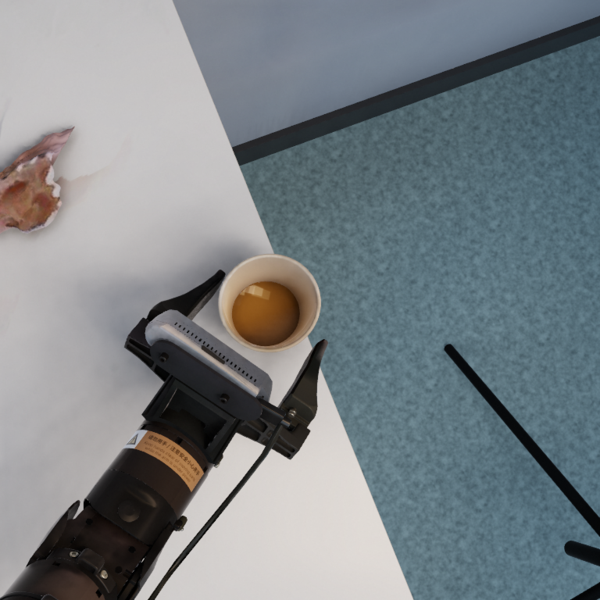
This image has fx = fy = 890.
distance camera the paper cup at (247, 305)
In inches, please.
=> ~28.3 inches
Say which is nearer to the lens: the surface at (249, 37) or the surface at (174, 542).
=> the surface at (174, 542)
camera-to-surface at (216, 66) minus camera-to-surface at (219, 284) (inches)?
=> ~16.9 inches
The ragged reddish-brown scrap at (36, 198) and the surface at (392, 189): which is further from the camera?
=> the surface at (392, 189)
Need depth of the surface at (598, 555) from the camera. In inches, please.
=> ~46.1 inches
